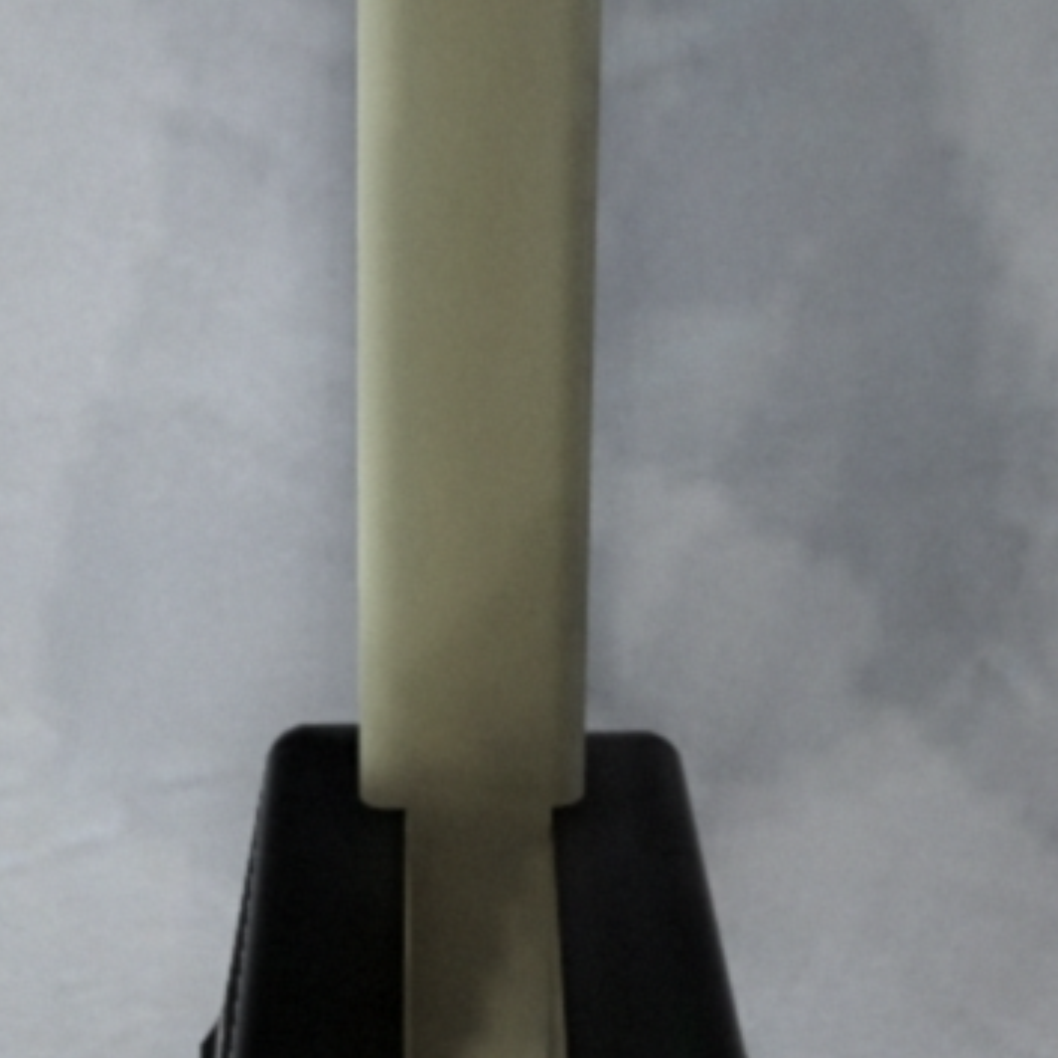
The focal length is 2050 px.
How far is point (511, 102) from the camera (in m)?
0.085
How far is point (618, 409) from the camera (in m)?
0.121
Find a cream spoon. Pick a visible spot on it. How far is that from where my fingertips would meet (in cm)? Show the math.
Where the fingertips would meet: at (466, 871), depth ~ 10.4 cm
Cream spoon: at (448, 28), depth ~ 8.5 cm
Forward = object depth - fingertip depth = 8.5 - 10.4 = -1.9 cm
Right of the fingertips ~ -0.1 cm
Down from the fingertips ~ -3.9 cm
Total distance = sqrt(forward**2 + right**2 + down**2) = sqrt((-1.9)**2 + (-0.1)**2 + (-3.9)**2) = 4.3 cm
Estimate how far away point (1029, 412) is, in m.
0.121
